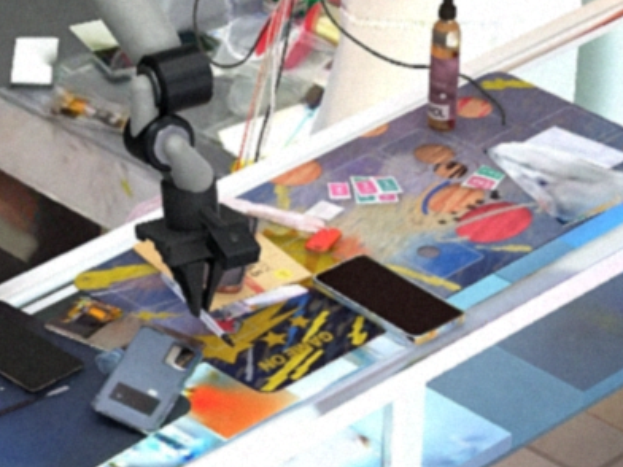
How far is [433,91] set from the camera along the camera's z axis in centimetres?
381.9

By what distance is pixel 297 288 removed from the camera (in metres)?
3.53

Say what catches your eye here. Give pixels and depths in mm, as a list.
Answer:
- amber spray bottle (450, 45): 3783 mm
- patterned mat (468, 227): 3662 mm
- clear plastic bag (577, 194): 3701 mm
- black screen panel (3, 340): 3425 mm

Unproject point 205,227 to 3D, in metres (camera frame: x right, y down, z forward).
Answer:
(-0.106, -0.006, 3.355)

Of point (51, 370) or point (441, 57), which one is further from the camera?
point (441, 57)

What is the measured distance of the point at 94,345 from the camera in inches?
135.17

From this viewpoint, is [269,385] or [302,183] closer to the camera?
[269,385]

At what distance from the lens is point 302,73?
4555 millimetres

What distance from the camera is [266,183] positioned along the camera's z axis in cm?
373.3

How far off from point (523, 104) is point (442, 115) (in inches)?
5.00

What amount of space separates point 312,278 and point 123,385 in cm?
30.7

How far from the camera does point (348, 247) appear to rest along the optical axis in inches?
142.55

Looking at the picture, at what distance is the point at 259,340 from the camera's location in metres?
3.46

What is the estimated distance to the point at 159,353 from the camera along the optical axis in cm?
340.3

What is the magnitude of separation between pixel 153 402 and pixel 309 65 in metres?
1.31

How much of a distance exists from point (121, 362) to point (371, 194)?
1.501 feet

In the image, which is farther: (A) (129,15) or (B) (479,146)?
(B) (479,146)

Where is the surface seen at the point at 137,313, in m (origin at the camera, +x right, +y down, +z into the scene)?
(-0.182, 0.084, 3.494)
